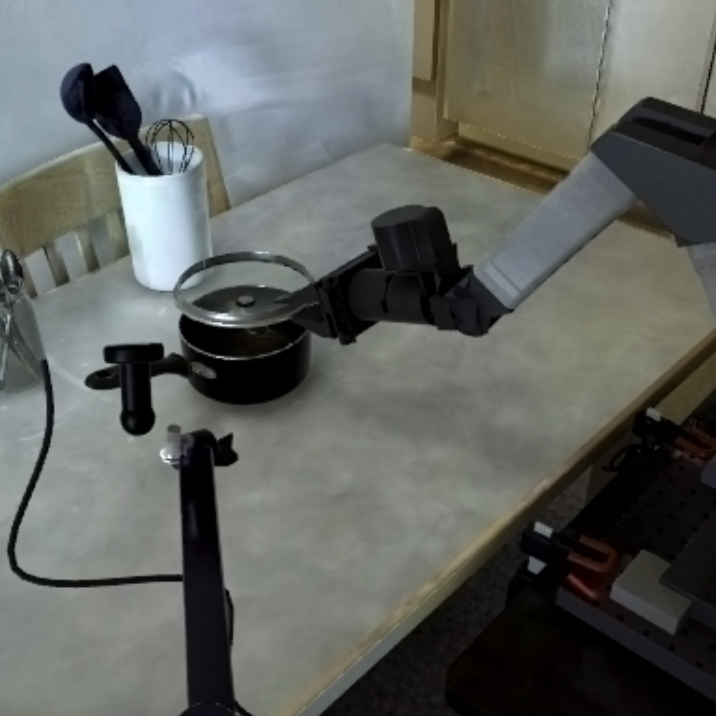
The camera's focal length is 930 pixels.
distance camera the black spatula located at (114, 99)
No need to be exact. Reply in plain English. About 128 centimetres.
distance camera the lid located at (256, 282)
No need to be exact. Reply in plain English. About 115 centimetres from the camera.
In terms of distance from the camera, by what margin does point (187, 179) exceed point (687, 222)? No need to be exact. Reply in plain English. Point (187, 179) is 51 centimetres farther back.
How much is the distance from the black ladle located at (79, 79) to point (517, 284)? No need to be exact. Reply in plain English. Straight line: 66 centimetres.
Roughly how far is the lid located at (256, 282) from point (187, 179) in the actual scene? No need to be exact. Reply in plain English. Approximately 20 centimetres.
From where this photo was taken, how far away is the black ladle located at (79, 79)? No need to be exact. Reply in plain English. I'd say 118 centimetres.
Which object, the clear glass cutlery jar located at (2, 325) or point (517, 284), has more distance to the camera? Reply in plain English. That would be the clear glass cutlery jar located at (2, 325).
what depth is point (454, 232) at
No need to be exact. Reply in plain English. Close to 148 centimetres.
